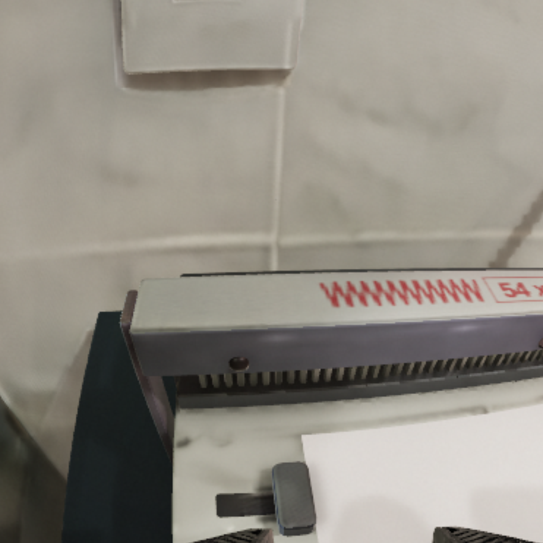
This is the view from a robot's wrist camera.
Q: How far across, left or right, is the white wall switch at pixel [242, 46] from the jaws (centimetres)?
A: 6.6 left
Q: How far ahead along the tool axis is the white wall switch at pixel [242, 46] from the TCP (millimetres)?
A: 132
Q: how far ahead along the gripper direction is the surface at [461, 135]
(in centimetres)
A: 21.7
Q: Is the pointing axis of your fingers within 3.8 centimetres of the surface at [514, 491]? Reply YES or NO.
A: NO
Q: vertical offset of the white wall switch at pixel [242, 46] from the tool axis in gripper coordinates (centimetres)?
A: 23.4 up
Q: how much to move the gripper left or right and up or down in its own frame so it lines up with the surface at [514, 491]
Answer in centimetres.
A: 8.2 right / 2.5 down
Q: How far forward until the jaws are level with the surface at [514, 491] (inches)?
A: 3.2
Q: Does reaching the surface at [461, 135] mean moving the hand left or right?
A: right
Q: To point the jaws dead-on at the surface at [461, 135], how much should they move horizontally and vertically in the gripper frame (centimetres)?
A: 9.6 right / 20.6 up
